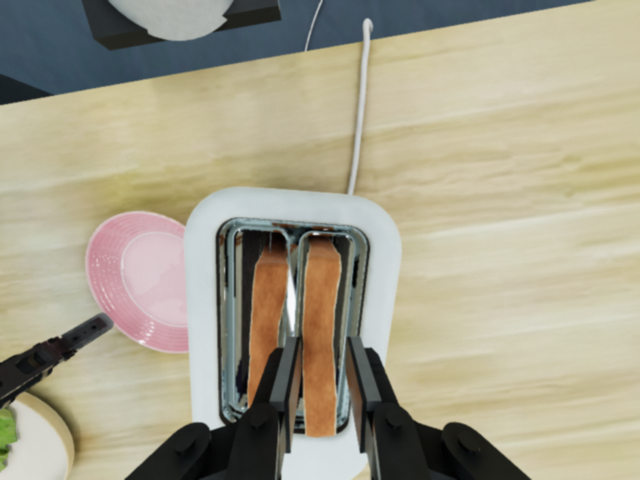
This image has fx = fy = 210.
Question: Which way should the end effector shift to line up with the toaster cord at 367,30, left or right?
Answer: For the toaster cord at 367,30, it's right.

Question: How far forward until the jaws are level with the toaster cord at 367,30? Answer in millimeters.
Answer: Something like 178 mm.

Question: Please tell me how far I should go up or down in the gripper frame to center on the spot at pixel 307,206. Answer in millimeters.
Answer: The up/down move of the end effector in its own frame that lines it up with the spot at pixel 307,206 is 74 mm up.

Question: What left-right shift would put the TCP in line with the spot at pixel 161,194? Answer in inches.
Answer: 8.1 in to the left to line up with the spot at pixel 161,194.

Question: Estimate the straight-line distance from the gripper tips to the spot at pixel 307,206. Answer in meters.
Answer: Around 0.080 m, I'd say.

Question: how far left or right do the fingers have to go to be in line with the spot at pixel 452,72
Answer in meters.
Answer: It comes to 0.153 m to the right.

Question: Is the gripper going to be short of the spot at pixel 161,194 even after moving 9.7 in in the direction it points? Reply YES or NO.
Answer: NO

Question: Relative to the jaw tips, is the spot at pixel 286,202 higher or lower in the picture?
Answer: The spot at pixel 286,202 is higher in the picture.

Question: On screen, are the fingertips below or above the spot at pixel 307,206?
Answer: The fingertips appear below the spot at pixel 307,206 in the frame.

